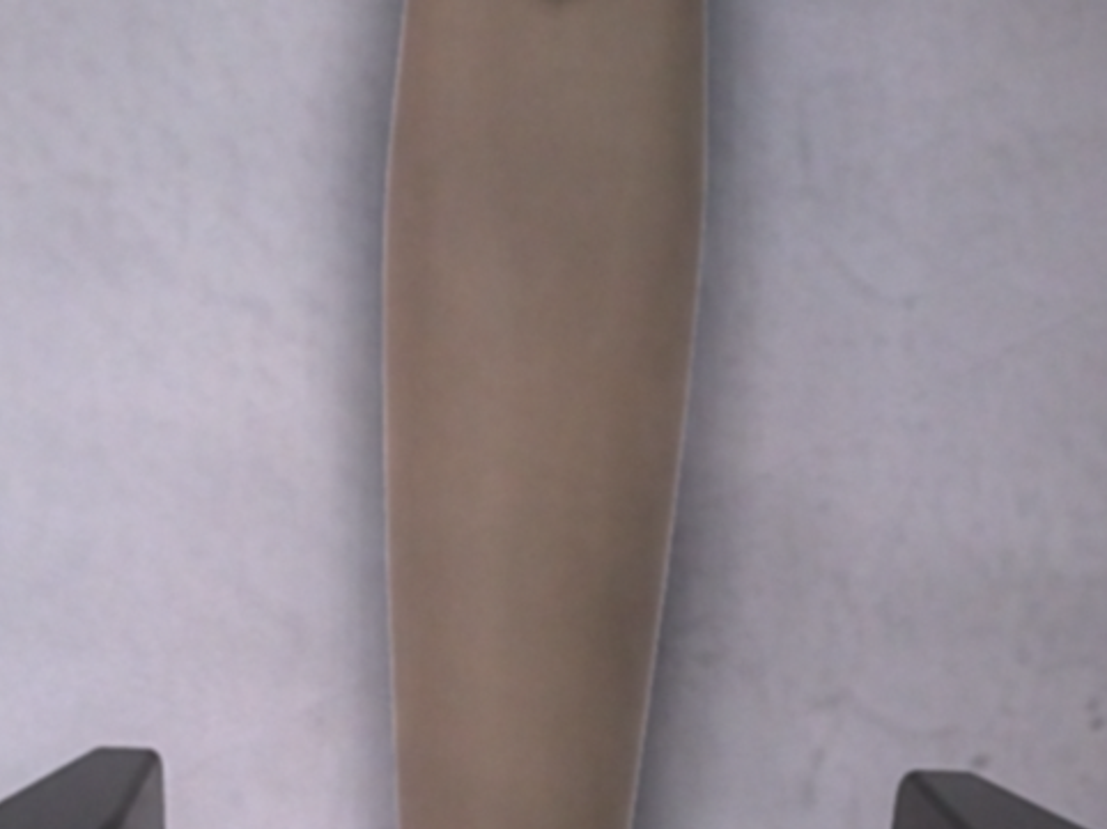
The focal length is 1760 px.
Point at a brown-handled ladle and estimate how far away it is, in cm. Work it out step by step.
Pixel: (577, 189)
Endpoints: (385, 551), (670, 551)
Apparent size = 670 − 385 = 285 px
Actual size ≈ 2.2 cm
Distance = focal length × actual size ÷ apparent size = 1760 × 2.2 ÷ 285 = 13.6 cm
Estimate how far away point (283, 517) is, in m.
0.151
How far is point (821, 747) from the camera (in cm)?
15.6
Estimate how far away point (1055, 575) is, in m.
0.151
